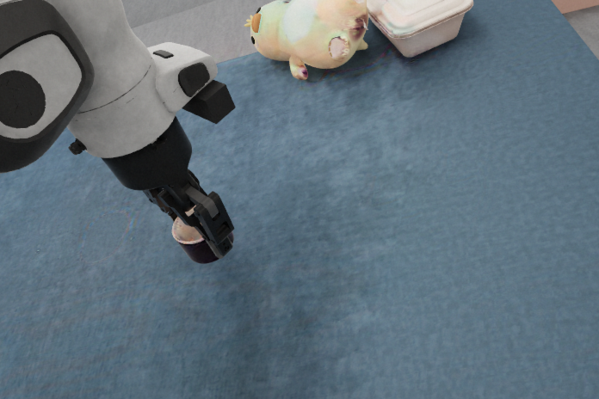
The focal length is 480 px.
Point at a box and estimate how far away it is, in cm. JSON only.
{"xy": [447, 27], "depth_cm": 70.8}
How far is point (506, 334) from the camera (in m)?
0.45
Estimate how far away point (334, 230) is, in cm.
57.8
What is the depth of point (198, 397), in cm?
49.7
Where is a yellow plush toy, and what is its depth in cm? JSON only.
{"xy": [335, 38], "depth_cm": 68.4}
